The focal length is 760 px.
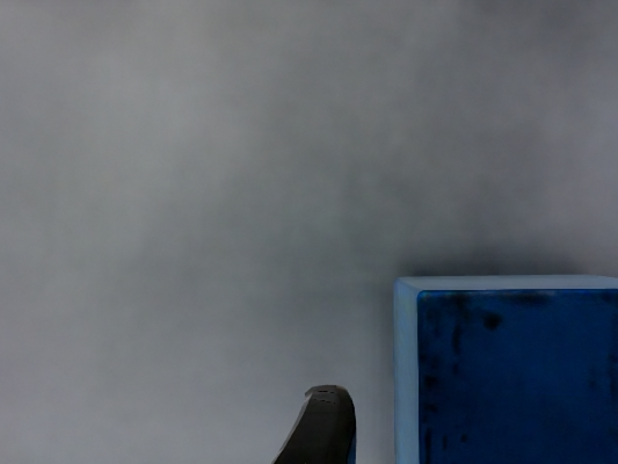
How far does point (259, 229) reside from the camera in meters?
0.188

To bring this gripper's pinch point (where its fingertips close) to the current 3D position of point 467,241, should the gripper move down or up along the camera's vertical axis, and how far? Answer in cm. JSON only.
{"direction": "up", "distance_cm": 3.0}

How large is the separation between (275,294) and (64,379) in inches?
2.21

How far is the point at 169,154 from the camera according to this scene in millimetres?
189

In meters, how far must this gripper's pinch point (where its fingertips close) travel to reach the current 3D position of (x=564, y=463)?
0.017

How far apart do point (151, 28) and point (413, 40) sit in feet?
0.214

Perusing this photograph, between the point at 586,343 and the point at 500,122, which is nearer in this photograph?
the point at 586,343

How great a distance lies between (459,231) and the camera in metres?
0.187

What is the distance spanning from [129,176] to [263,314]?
0.048 metres

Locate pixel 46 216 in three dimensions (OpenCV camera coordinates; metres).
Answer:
(-0.065, -0.004, 0.189)

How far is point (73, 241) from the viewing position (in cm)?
18.9

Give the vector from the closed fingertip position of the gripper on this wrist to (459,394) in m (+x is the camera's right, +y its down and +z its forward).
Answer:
(-0.018, -0.003, 0.015)

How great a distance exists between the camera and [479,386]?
5.36 inches

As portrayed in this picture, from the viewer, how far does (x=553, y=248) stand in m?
0.186

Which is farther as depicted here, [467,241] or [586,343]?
[467,241]

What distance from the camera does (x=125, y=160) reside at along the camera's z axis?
0.189 meters

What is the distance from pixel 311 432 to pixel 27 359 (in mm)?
113

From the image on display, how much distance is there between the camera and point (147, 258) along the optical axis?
0.189m

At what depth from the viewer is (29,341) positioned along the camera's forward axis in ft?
0.620

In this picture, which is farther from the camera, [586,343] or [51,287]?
[51,287]

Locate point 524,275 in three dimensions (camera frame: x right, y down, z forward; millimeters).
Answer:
(53, 11, 184)

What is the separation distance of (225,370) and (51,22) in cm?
9.6

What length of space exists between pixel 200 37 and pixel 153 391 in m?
0.088

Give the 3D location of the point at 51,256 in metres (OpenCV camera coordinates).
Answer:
(-0.064, 0.006, 0.189)
